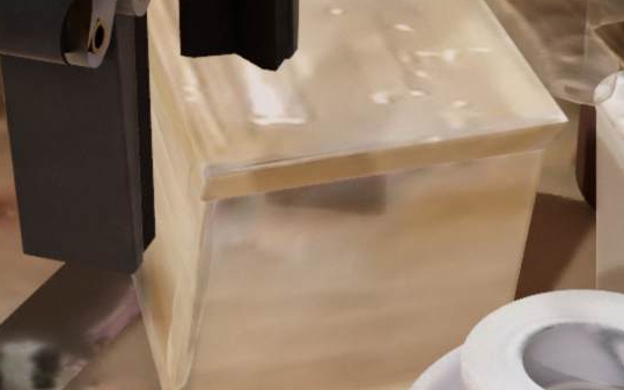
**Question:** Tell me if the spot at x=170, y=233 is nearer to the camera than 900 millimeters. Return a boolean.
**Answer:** True

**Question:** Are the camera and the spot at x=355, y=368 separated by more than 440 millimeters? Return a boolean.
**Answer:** True

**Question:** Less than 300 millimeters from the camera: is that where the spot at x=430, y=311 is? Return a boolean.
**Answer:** False

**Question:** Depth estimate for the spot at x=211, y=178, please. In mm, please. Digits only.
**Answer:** 630

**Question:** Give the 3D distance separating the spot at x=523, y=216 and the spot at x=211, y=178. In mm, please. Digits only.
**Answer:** 92

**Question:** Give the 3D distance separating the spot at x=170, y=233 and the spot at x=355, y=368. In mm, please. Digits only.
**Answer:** 61

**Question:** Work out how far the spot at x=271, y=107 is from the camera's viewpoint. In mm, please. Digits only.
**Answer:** 656

